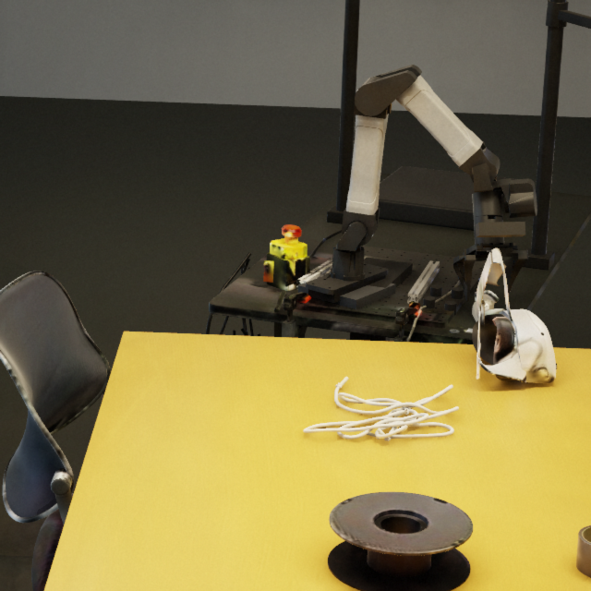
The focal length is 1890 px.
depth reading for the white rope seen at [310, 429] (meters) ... 3.07
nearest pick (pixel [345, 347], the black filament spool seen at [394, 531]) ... black filament spool seen at [394, 531]
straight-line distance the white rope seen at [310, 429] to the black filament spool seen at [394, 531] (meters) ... 0.45
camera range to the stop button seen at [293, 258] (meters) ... 3.81
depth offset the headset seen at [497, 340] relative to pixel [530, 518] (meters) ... 0.51
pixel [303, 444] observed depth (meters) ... 3.05
